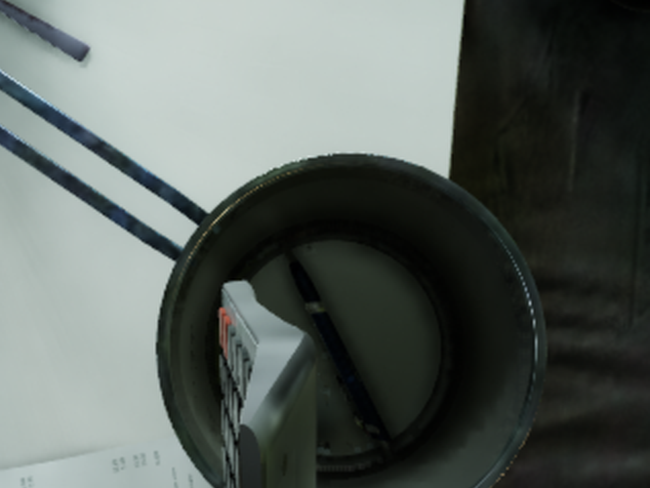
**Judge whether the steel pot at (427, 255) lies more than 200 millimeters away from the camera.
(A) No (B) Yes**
B

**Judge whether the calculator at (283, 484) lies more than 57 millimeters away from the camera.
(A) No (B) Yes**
B

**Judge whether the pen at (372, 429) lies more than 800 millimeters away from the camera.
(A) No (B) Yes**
A

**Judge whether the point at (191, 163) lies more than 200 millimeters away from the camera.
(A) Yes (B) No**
A

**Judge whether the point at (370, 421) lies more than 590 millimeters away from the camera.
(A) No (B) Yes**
A

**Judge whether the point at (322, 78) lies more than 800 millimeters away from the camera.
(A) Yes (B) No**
B

